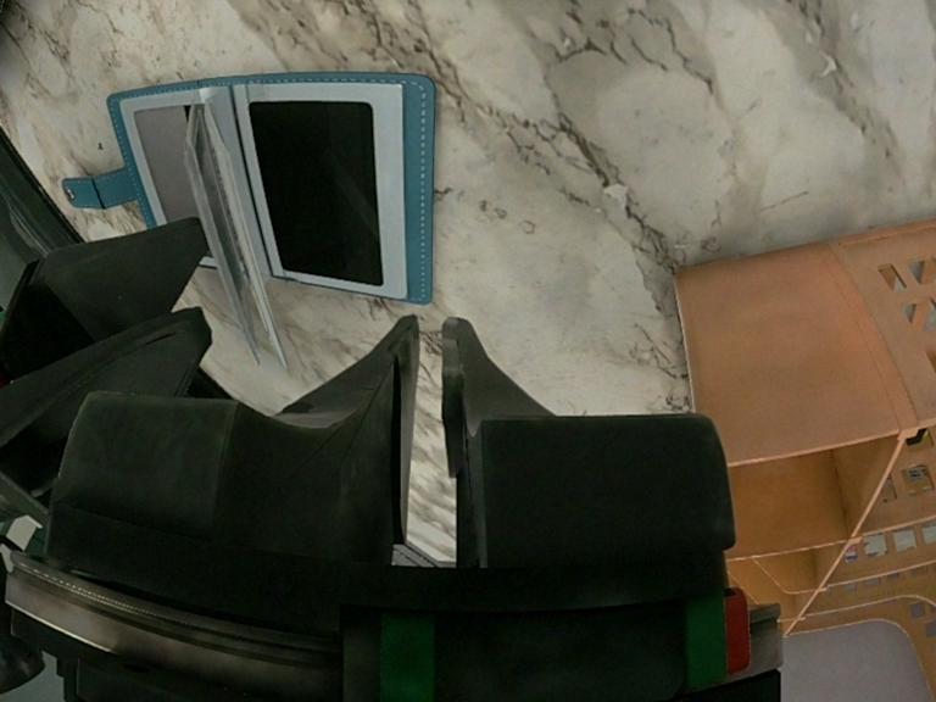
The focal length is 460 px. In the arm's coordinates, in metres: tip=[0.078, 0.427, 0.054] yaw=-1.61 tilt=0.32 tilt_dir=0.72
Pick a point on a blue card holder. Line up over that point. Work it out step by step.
Blue card holder: pixel (408, 110)
Going straight down, the gripper lands at: (472, 222)
Gap right in the image ≈ -0.023 m
Gap up in the image ≈ 0.046 m
Image right, in the arm's axes = (cos(yaw), sin(yaw)) = (cos(-1.61), sin(-1.61)) = (-0.039, -0.999)
Image up, in the arm's axes = (-sin(yaw), cos(yaw)) = (0.999, -0.039)
Move = gap right × image right + gap up × image up = -0.023 × (-0.039, -0.999) + 0.046 × (0.999, -0.039) = (0.047, 0.021) m
Goal = tip + move = (0.078, 0.427) + (0.047, 0.021) = (0.125, 0.448) m
Length of the move = √(0.047² + 0.021²) = 0.051 m
Already lined up (within 0.02 m)? 0.051 ≥ 0.02, so no
